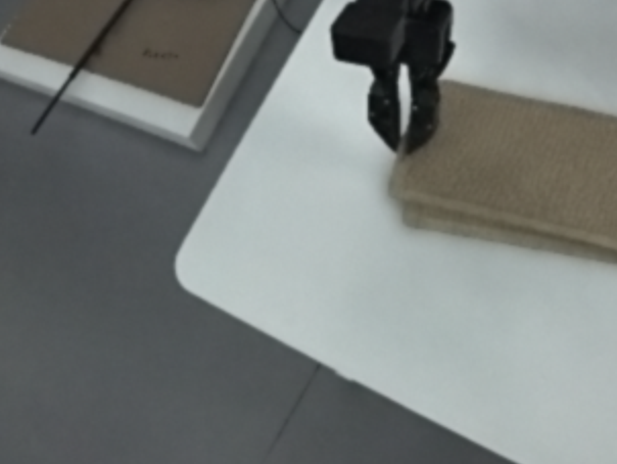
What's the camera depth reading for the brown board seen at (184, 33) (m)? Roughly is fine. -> 1.7 metres.
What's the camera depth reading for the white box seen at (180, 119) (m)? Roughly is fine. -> 1.6 metres.
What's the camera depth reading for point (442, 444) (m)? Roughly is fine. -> 1.3 metres.
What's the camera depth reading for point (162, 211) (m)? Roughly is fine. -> 1.7 metres.
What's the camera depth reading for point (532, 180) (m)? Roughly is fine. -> 0.7 metres.
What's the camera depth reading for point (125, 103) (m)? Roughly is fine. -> 1.7 metres.
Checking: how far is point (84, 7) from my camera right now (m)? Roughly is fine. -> 1.9 metres.
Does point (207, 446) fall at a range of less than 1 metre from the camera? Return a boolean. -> False
